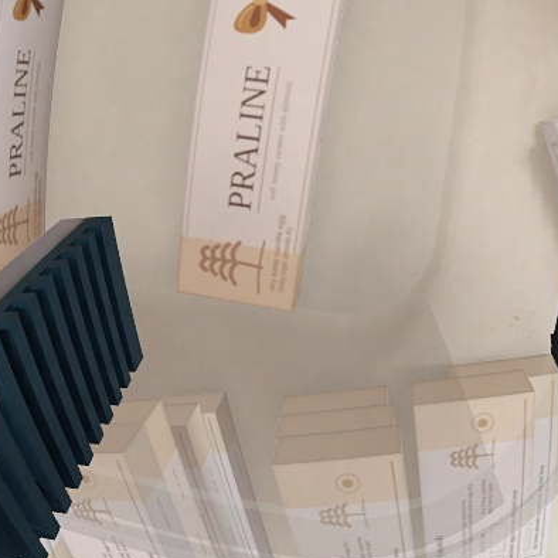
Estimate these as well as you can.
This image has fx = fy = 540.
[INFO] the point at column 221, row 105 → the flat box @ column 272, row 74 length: 2.4 cm
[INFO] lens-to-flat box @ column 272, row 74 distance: 20.2 cm
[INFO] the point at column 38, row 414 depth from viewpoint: 5.5 cm
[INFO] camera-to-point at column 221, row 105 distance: 20.9 cm
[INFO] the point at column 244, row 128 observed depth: 21.0 cm
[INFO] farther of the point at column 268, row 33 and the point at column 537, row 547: the point at column 537, row 547
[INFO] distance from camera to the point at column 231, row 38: 20.0 cm
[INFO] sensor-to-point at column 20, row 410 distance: 5.0 cm
